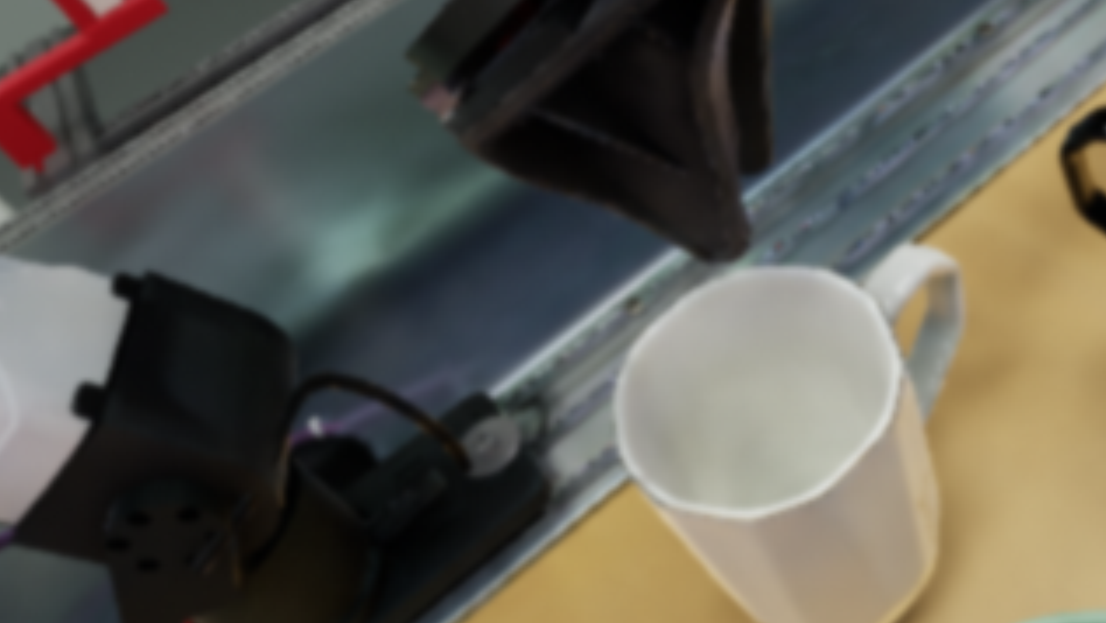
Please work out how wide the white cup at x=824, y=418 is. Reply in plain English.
Maybe 0.090 m.
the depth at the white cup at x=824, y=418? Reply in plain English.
The white cup at x=824, y=418 sits about 0.346 m away.
